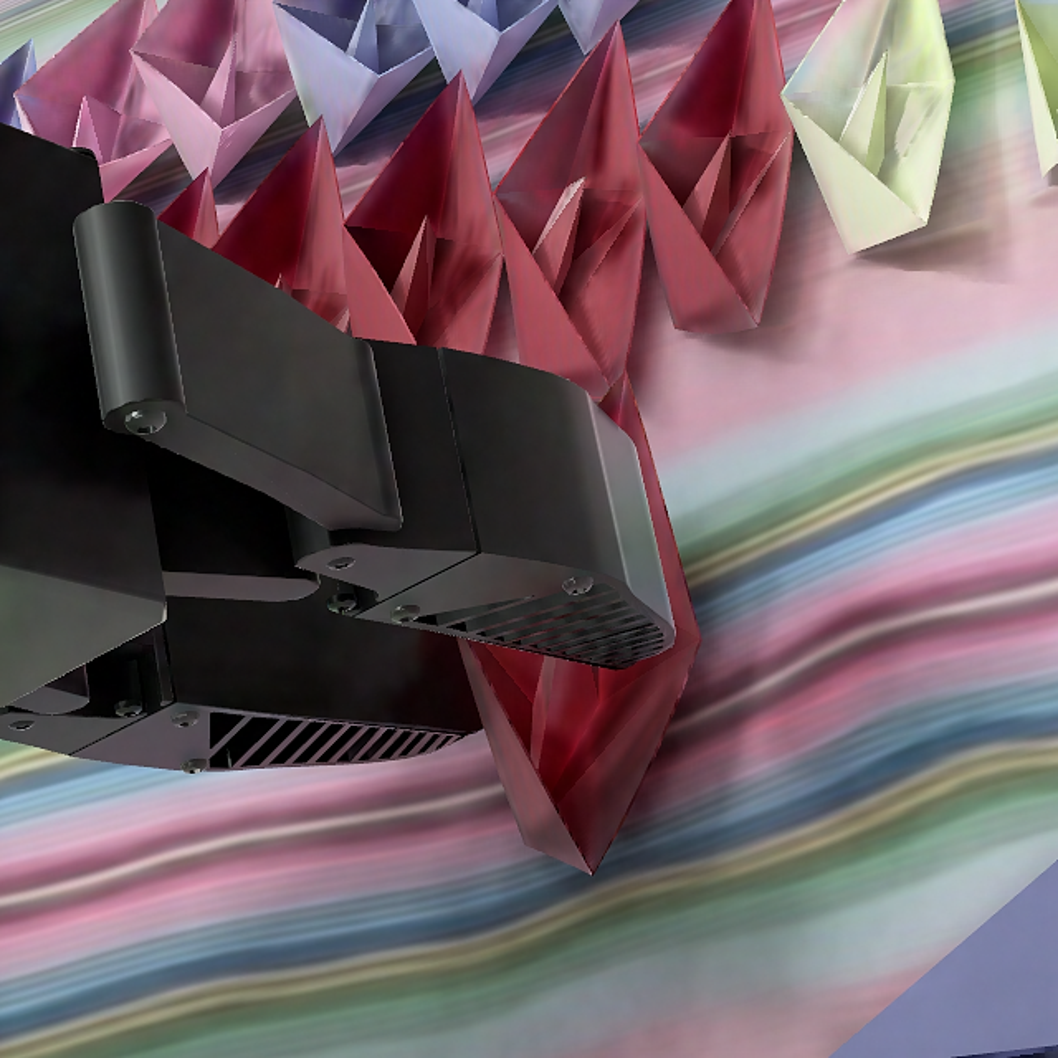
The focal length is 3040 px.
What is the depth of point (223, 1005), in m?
0.424
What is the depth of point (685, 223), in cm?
49.7
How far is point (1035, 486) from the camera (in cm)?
43.3
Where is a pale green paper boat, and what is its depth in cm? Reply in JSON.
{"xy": [842, 91], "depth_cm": 52.5}
